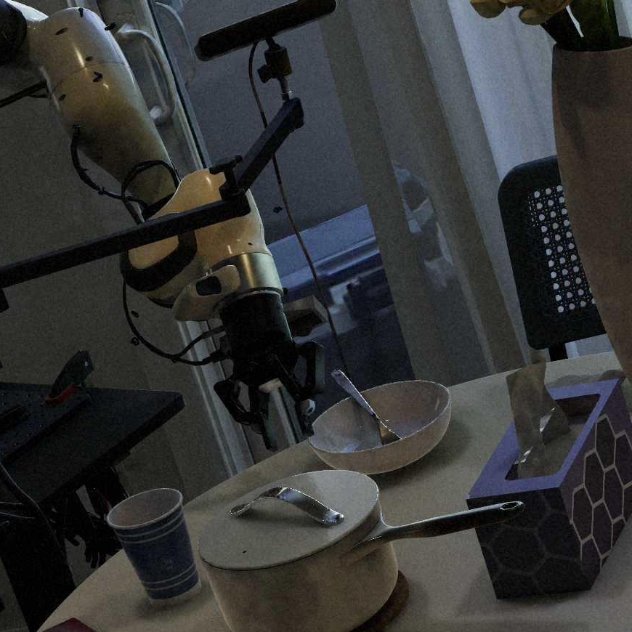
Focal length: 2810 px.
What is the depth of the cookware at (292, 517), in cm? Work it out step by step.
Actual size: about 20.2 cm
Edges: (197, 550), (378, 489)
Size in pixels = sqrt((378 - 197)^2 + (550 - 489)^2) = 191 px
Depth = focal length * actual size / size in pixels = 2810 * 20.2 / 191 = 297.2 cm
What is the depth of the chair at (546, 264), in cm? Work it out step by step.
Actual size: about 25.4 cm
Edges: (519, 165), (568, 342)
Size in pixels = sqrt((568 - 519)^2 + (342 - 165)^2) = 184 px
Depth = focal length * actual size / size in pixels = 2810 * 25.4 / 184 = 387.9 cm
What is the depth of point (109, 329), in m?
4.472
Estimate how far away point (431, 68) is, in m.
3.992
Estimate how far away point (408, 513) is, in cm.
319.7
